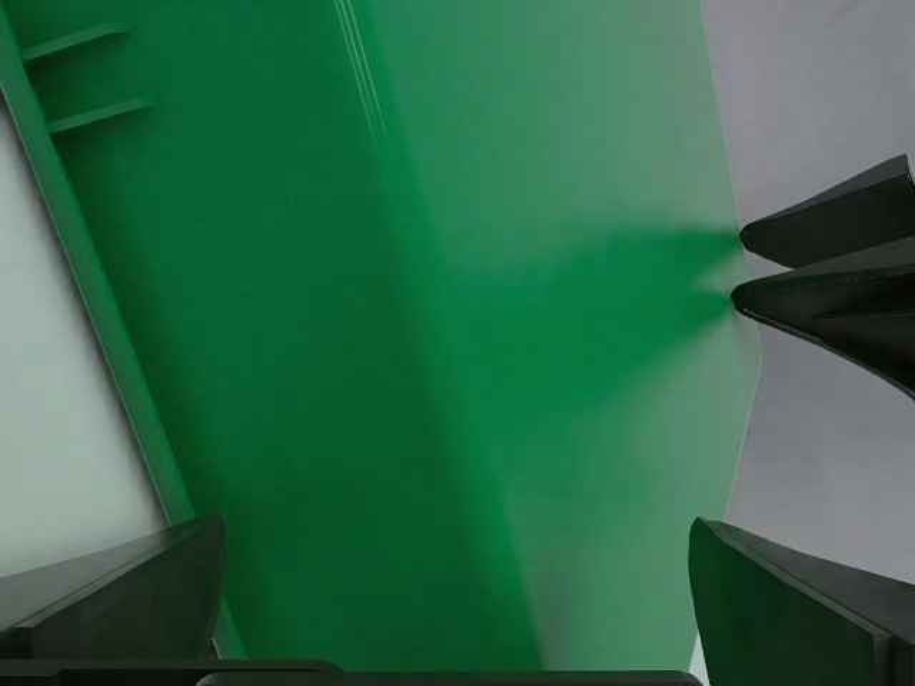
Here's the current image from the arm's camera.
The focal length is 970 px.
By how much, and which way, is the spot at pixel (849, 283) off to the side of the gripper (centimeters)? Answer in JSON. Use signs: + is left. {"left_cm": -16.4}
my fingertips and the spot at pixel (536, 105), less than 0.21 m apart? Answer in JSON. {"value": true}
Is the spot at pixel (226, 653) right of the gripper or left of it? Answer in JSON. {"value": "left"}
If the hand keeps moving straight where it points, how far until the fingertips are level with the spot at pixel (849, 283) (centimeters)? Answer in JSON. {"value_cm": 22.1}
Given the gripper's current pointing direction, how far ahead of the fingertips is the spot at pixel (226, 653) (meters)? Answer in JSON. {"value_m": 0.008}
